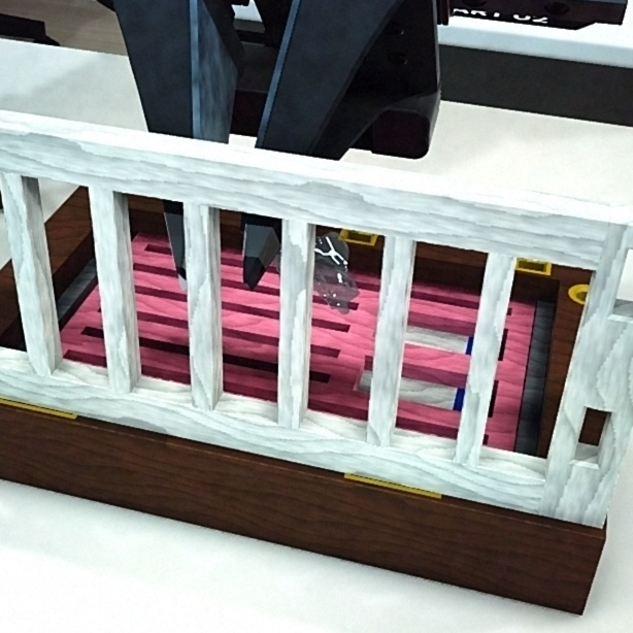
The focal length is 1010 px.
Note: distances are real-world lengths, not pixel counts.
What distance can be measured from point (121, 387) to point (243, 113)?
0.116m

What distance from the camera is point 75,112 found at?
0.499m

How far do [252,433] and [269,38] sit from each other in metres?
0.136

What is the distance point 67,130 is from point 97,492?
109mm

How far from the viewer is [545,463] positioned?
0.248m

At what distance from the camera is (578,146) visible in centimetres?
48.9

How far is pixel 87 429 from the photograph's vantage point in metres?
0.271

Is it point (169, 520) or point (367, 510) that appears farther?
point (169, 520)

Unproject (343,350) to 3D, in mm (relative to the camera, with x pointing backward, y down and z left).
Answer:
(-321, 11, -9)

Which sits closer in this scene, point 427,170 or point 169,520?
point 169,520

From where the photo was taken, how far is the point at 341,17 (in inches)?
8.91

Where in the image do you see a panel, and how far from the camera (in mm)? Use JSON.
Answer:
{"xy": [526, 223], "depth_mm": 206}

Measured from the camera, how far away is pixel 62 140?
22.4 cm

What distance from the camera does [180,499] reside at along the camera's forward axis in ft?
0.909

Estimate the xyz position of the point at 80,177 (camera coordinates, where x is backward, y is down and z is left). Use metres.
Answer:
(-0.228, -0.031, 0.053)

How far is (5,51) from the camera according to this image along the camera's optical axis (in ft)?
1.840

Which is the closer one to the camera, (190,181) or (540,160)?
(190,181)

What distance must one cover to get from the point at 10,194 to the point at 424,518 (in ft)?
0.424
